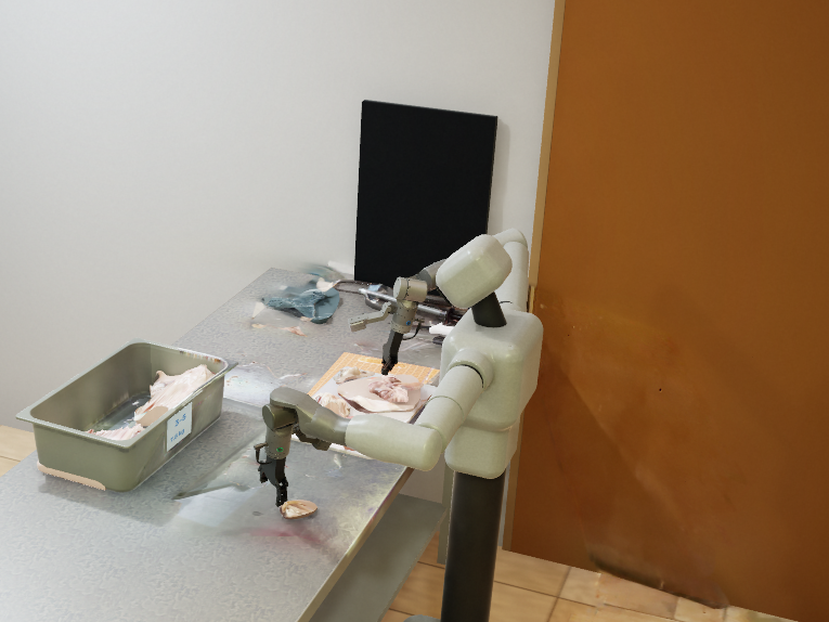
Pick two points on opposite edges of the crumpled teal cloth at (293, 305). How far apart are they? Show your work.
Actual size ≈ 23.3 cm
Endpoints: (265, 305), (337, 305)
Size in the image = 337 - 265 = 72 px
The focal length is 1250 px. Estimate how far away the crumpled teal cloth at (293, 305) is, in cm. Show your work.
Depth = focal length · actual size / size in the image = 1250 · 23.3 / 72 = 404.5 cm
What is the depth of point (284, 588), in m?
2.676
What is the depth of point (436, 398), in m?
2.703
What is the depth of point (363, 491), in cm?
304.5
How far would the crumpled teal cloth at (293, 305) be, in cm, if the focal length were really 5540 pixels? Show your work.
Depth = focal length · actual size / size in the image = 5540 · 23.3 / 72 = 1792.8 cm
